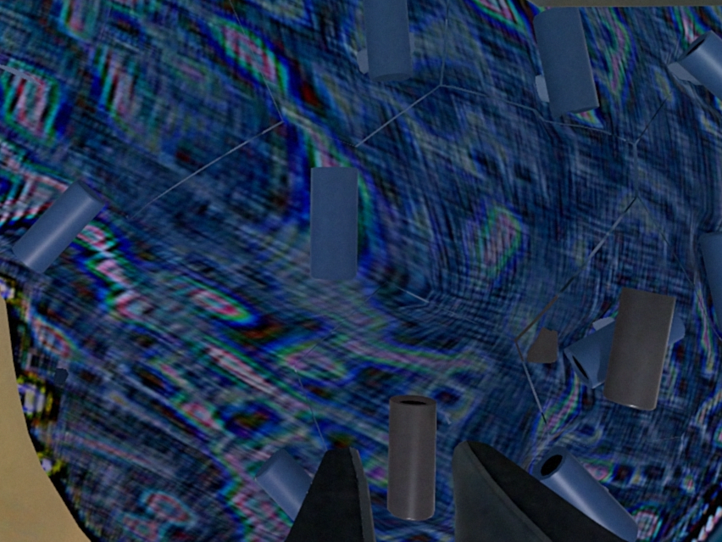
Measure the dark grey sleeve near column 421, row 440 for me, longest side.
Answer: Around 2.1 centimeters long.
How far does the blue sleeve near column 711, row 55 lie from the point of view of this shot?
Answer: I'd say 13.5 centimeters.
